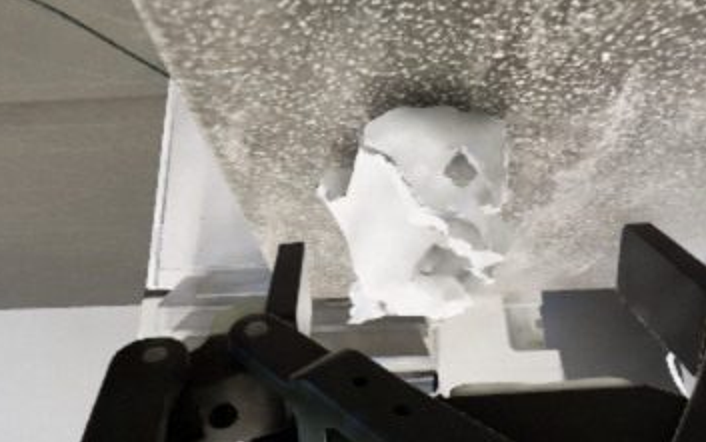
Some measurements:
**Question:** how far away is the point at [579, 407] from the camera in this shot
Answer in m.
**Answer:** It's roughly 0.095 m from the lens.

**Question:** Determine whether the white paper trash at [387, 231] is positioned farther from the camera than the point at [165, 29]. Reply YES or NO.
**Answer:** YES.

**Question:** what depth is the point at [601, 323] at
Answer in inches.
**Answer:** It's about 52.5 in away.

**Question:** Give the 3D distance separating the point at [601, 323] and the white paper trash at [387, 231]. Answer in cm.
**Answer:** roughly 121.7 cm

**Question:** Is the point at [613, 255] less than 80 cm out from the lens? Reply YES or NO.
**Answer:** YES.

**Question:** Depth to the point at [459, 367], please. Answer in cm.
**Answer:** I'd say 95.2 cm.

